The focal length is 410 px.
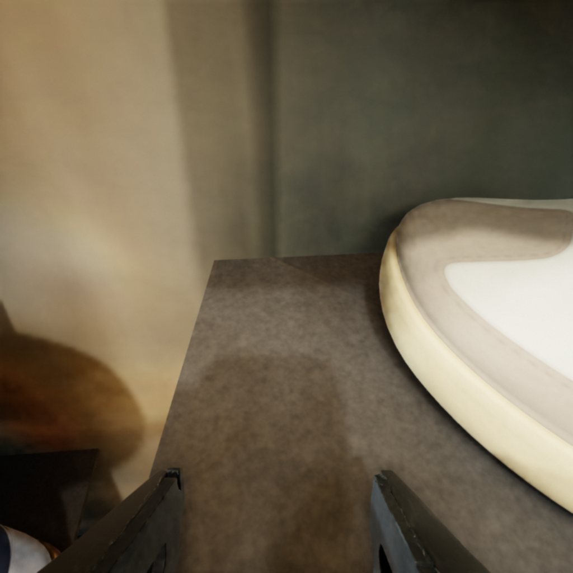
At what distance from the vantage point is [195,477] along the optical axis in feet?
0.371

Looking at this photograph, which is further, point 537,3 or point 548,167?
point 548,167

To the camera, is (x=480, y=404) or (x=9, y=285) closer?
(x=480, y=404)

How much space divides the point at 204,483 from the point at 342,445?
0.132 feet

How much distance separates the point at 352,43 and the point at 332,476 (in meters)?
0.128

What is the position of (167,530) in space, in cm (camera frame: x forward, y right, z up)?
(7.9, -2.3, -4.7)

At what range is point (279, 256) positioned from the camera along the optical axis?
17.9 cm

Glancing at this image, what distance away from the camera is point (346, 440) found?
12.2 centimetres

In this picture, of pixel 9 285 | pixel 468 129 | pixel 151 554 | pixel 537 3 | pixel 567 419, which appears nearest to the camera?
pixel 151 554

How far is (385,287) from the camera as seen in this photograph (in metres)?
0.135

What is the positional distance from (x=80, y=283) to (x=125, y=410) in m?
0.104

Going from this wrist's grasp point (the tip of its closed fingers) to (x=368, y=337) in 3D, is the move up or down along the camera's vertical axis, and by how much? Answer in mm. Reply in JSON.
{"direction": "up", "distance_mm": 27}

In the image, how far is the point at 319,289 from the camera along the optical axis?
0.166m

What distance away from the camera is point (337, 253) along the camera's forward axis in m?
0.181

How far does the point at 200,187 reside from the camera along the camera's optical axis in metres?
0.153

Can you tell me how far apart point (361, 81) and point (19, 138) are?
114mm

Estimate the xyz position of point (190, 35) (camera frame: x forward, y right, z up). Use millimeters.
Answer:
(120, -28, 74)

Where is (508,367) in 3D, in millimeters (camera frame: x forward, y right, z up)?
(103, 56, -20)

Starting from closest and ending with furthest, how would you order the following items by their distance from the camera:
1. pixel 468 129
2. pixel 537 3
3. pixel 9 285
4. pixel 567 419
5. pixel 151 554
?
pixel 151 554, pixel 567 419, pixel 537 3, pixel 468 129, pixel 9 285

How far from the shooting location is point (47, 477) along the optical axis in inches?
10.28

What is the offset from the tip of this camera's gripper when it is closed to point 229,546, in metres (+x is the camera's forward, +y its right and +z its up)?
(0.011, -0.012, -0.019)

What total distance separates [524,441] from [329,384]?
0.056 meters

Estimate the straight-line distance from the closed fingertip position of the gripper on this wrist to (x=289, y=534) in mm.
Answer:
22

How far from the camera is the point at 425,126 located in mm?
146

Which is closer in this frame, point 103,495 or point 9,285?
point 9,285

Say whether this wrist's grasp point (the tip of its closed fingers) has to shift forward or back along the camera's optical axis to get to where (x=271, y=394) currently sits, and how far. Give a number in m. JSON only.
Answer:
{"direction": "forward", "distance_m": 0.041}

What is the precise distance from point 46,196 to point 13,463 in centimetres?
21.0
